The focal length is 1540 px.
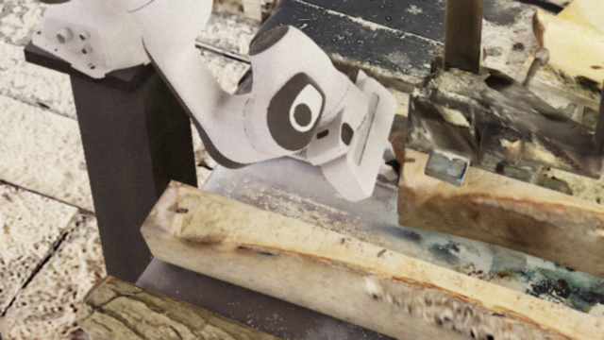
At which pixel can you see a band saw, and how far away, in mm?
(442, 107), 2115 mm

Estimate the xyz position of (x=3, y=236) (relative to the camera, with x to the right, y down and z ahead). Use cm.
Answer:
(-68.5, 15.3, 353.1)

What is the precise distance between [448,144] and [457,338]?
0.280m

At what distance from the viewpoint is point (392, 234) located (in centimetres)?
228.7

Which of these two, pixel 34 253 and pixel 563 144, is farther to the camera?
pixel 34 253

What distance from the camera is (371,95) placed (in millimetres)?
2246

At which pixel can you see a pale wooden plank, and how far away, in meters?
[427,295], 2.064 meters

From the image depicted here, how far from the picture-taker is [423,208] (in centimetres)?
222.9

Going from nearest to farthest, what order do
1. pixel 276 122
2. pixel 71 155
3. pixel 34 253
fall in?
pixel 276 122, pixel 34 253, pixel 71 155

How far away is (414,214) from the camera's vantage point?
7.362ft

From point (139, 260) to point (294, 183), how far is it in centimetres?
60.4

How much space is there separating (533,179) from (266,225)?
1.402 feet

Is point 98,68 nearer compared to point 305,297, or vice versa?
point 305,297

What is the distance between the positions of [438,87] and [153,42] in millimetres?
394

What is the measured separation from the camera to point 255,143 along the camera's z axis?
6.876 ft

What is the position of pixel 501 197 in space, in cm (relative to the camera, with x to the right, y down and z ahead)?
(28.5, 4.0, 219.7)

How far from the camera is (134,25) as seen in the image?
8.147 feet

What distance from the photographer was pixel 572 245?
2.197 m

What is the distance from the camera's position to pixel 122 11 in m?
2.456
